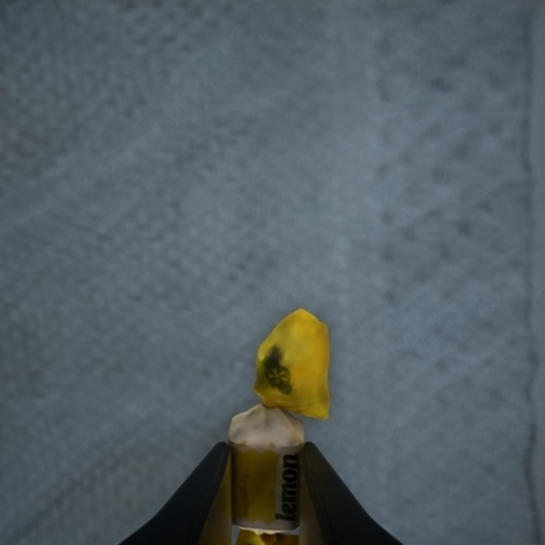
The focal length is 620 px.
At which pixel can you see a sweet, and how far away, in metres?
(279, 362), 0.111 metres

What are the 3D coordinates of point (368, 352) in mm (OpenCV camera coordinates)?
(27, 23, 176)

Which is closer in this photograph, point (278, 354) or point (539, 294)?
point (278, 354)

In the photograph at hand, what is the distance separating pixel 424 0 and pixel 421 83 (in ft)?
0.067

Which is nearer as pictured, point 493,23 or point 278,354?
point 278,354

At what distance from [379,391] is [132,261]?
8.0cm

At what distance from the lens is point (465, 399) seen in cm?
18.1

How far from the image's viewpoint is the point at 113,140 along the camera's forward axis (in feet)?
0.537

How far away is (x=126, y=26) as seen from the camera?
0.157 metres

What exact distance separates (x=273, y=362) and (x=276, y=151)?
0.245ft

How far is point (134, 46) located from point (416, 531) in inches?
6.30

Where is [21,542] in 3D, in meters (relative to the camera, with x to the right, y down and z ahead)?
(-0.076, 0.082, 0.188)

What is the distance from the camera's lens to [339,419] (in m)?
0.179

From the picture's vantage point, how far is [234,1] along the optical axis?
156 millimetres

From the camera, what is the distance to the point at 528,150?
0.168m

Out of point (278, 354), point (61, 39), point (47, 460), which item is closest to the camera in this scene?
point (278, 354)

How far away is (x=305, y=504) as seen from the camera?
0.094 metres

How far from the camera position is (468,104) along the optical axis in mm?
166
